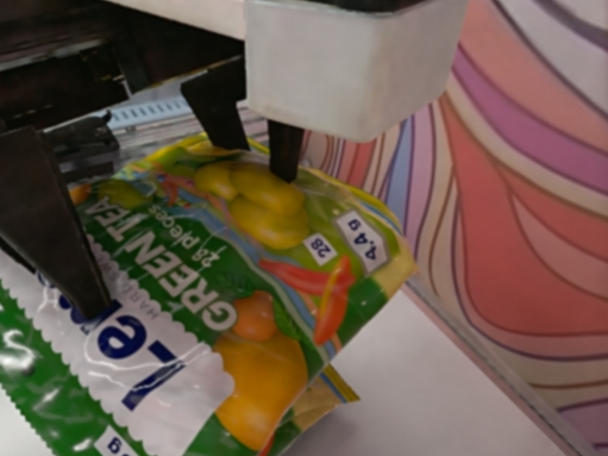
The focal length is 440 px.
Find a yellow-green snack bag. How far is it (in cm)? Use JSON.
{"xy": [283, 280], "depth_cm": 14.1}
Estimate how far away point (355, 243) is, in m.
0.157
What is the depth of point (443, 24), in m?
0.072
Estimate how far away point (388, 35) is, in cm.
6.1
